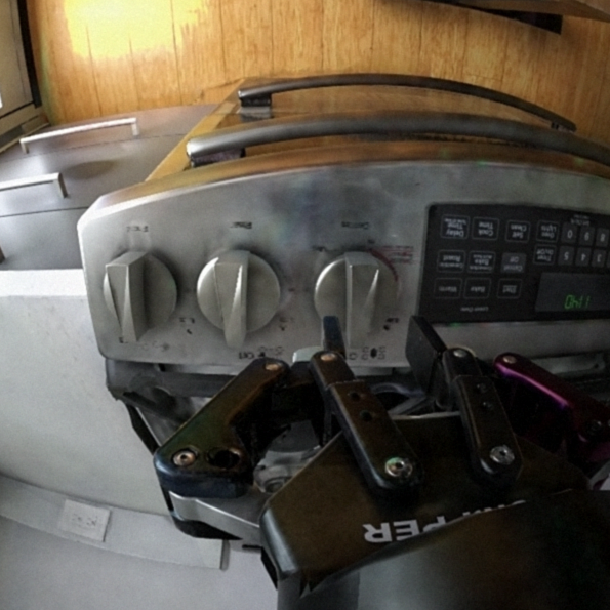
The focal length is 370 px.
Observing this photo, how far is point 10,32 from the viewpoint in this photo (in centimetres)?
64.6

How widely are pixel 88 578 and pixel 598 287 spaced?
971 mm

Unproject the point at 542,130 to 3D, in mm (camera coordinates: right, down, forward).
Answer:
(244, -175, 299)

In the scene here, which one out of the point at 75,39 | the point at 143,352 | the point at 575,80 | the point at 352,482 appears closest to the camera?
the point at 352,482

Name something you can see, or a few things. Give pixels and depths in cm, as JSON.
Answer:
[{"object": "range knob", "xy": [367, 278], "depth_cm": 19.8}]

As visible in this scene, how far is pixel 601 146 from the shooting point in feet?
0.993

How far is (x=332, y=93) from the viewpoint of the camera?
67.6cm

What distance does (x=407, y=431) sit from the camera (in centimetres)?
9.3

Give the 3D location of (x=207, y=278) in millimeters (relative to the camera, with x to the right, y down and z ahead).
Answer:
(-58, -16, 217)

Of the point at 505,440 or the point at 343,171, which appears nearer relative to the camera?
the point at 505,440

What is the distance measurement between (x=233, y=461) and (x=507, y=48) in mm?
1238

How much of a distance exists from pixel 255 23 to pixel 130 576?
136.6cm

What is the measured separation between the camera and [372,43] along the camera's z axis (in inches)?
33.03

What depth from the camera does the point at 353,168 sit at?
20.9cm

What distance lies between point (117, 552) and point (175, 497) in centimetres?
80.7

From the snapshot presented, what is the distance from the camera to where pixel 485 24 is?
0.767 m

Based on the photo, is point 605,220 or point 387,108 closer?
point 605,220

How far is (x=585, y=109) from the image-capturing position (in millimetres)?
894
